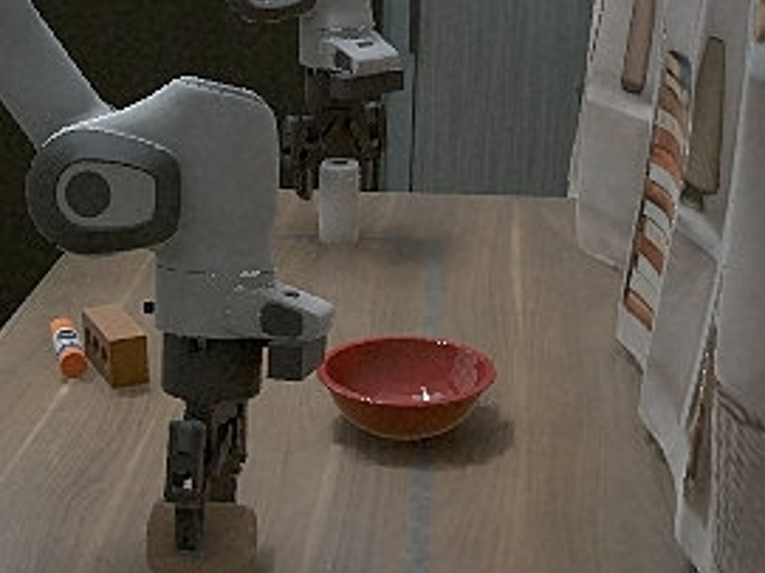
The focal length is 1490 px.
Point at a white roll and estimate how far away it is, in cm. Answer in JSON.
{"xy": [331, 207], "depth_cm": 186.6}
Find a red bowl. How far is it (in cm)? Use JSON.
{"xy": [416, 396], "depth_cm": 145.0}
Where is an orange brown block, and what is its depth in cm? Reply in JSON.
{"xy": [128, 351], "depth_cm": 147.7}
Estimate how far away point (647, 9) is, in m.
1.66
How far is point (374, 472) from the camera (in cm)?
131.5
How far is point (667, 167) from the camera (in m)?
1.43
